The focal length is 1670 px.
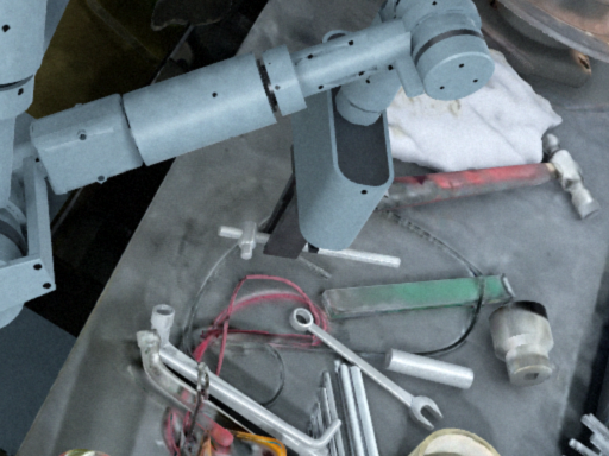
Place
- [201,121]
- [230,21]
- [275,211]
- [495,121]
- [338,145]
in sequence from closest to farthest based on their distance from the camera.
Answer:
[201,121], [338,145], [275,211], [495,121], [230,21]

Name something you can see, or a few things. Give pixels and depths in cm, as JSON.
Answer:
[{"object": "red handled hammer", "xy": [472, 185], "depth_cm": 161.9}, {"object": "large grey socket", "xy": [513, 330], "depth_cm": 149.5}]

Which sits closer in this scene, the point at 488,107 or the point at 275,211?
the point at 275,211

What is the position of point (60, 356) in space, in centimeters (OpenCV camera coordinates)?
(-27.6, 14.6, 188.3)

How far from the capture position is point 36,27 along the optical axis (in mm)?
1019

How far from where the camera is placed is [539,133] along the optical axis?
66.80 inches

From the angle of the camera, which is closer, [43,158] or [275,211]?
[43,158]

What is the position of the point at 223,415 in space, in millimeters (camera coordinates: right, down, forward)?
(-65, 150, 1340)

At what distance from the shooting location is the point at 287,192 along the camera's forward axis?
4.495ft

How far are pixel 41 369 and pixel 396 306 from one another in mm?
531

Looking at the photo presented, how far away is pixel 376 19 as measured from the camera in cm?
120.2

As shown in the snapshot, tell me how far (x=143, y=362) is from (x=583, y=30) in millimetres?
628

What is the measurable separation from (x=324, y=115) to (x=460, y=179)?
14.59 inches

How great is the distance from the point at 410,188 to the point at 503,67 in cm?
20.8

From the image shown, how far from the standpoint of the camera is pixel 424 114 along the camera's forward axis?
162.2cm

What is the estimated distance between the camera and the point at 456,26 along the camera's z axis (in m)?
1.129

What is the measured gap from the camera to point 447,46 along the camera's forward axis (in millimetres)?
1120

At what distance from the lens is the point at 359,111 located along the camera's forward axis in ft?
4.121
